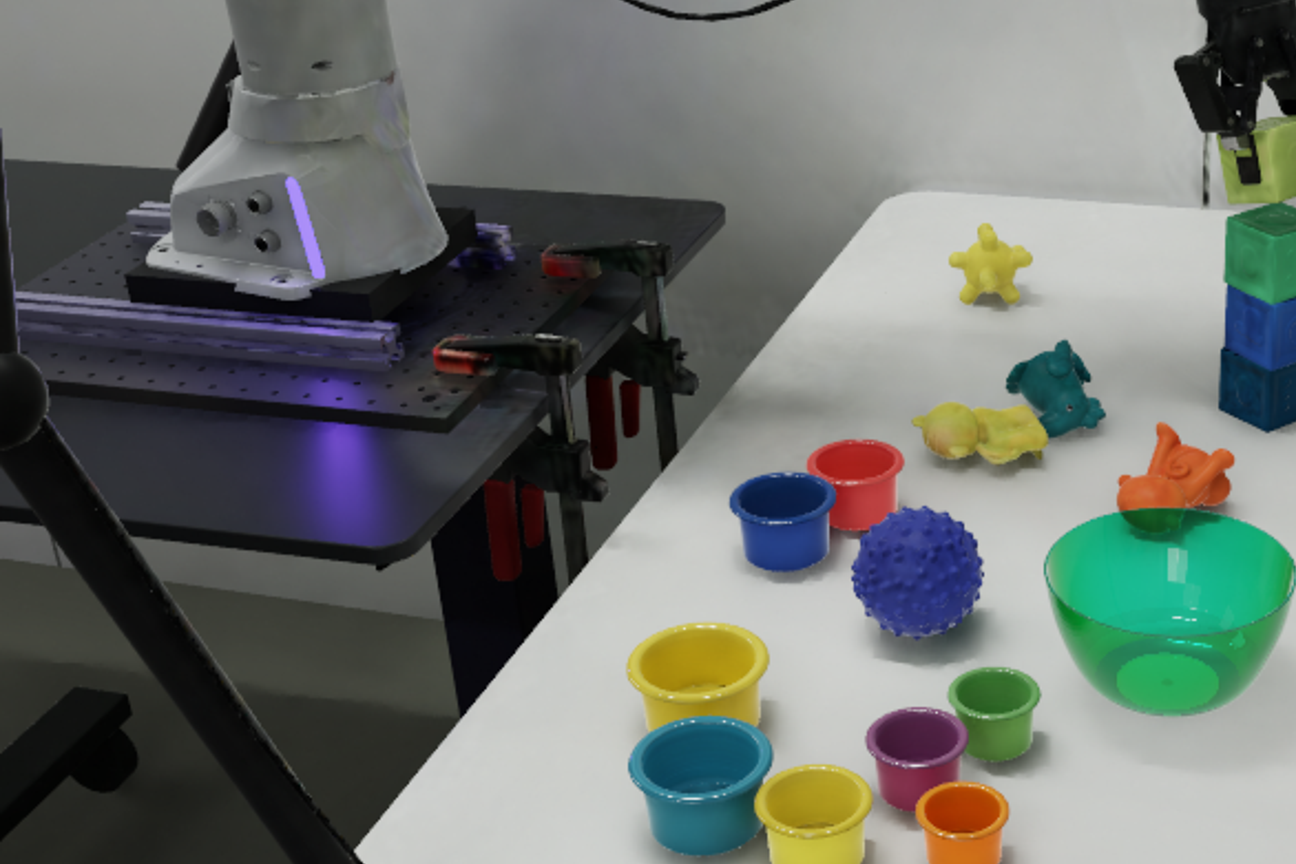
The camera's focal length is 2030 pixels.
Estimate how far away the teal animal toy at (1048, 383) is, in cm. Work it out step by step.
Real size ≈ 6.5 cm
Edges: (1035, 357), (1073, 430)
Size in the image = sqrt((1073 - 1035)^2 + (430 - 357)^2) = 82 px
Distance from the camera = focal length * real size / size in the image = 2030 * 6.5 / 82 = 160.9 cm
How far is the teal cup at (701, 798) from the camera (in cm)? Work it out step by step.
Real size ≈ 8.3 cm
Edges: (701, 715), (701, 855)
Size in the image = 855 - 715 = 140 px
Distance from the camera = focal length * real size / size in the image = 2030 * 8.3 / 140 = 120.3 cm
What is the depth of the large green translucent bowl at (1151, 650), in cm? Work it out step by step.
Real size ≈ 13.7 cm
Edges: (1052, 613), (1289, 613)
Size in the image = 1289 - 1052 = 237 px
Distance from the camera = focal length * real size / size in the image = 2030 * 13.7 / 237 = 117.3 cm
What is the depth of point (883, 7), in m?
1.98
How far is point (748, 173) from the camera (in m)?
2.11
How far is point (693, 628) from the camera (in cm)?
125.9
